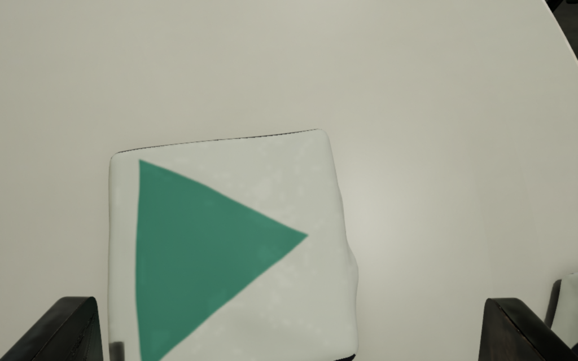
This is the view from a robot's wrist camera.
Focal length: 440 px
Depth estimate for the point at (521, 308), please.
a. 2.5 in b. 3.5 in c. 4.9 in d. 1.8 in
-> b. 3.5 in
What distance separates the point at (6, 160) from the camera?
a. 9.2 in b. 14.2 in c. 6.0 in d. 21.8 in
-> a. 9.2 in
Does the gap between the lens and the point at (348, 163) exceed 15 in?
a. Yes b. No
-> b. No
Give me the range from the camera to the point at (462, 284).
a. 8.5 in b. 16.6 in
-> a. 8.5 in
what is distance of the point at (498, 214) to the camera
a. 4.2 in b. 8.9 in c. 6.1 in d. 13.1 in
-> b. 8.9 in
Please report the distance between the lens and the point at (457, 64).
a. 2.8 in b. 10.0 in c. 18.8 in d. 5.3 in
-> b. 10.0 in
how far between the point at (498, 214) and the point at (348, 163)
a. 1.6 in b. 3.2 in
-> b. 3.2 in
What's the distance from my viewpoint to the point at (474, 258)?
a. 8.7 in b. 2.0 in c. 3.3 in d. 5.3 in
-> a. 8.7 in
